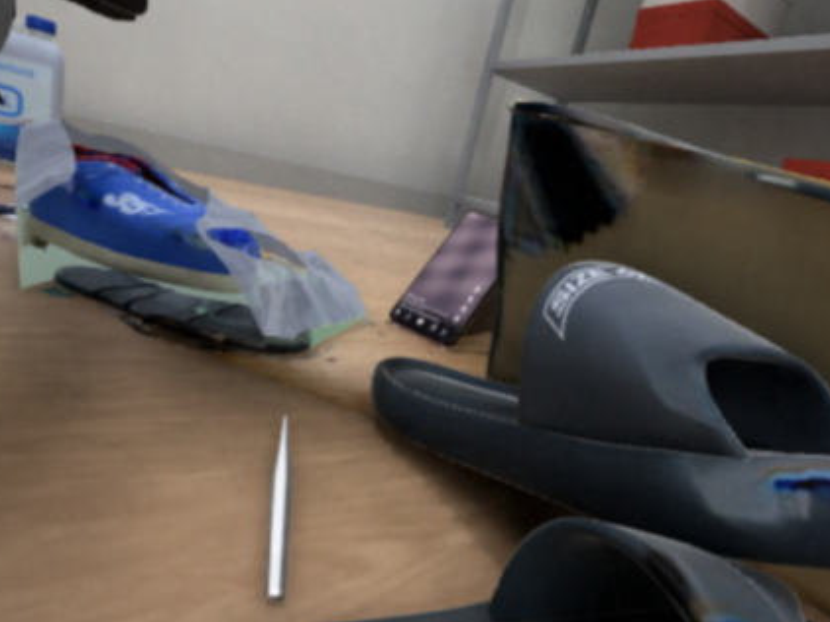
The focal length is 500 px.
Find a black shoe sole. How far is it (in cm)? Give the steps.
Pixel: (229, 333)
Endpoints: (53, 278), (310, 345)
Size in pixels = sqrt((310 - 53)^2 + (345 - 278)^2) = 266 px
Actual size: about 22.0 cm
Depth = focal length * actual size / size in pixels = 500 * 22.0 / 266 = 41.4 cm
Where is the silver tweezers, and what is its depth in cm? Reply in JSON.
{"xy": [284, 459], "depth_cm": 24.4}
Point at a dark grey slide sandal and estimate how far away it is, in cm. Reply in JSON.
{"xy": [638, 418], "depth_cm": 17.0}
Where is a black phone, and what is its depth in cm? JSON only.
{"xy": [459, 292], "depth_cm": 51.6}
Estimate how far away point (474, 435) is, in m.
0.24
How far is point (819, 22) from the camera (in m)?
1.25
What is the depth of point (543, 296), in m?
0.22
